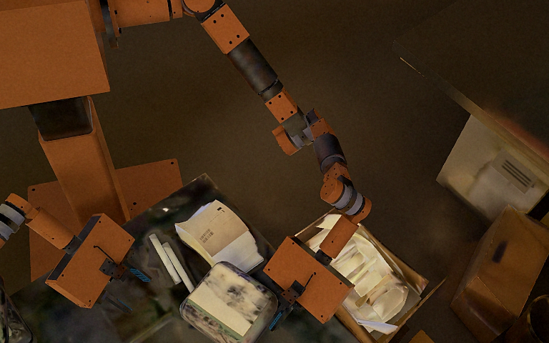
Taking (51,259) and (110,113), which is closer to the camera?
(51,259)

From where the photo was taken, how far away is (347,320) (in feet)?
4.22

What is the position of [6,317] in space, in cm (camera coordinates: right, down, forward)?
(-55.0, 30.0, 111.9)

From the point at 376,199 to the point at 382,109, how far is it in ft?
1.74

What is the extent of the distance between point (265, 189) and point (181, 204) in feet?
3.17

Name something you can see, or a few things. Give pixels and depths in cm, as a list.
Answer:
- brown carton (500, 267): 191.3 cm
- white cylinder (172, 274): 132.1 cm

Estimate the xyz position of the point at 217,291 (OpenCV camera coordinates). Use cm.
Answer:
(-11.9, 25.2, 114.1)

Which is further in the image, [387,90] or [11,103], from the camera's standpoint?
[387,90]

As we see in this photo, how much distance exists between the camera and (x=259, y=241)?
1397 millimetres

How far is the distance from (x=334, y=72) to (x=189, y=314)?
6.384ft

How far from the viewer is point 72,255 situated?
39.62 inches

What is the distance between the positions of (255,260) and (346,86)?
1613mm

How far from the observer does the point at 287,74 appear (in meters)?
2.79

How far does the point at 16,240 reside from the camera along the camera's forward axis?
2.19 m

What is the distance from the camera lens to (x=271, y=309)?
1133 millimetres

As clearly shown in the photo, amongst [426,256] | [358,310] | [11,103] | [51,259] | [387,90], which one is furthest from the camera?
[387,90]

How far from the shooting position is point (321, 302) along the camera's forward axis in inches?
40.70

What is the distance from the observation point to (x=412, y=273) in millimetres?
1391
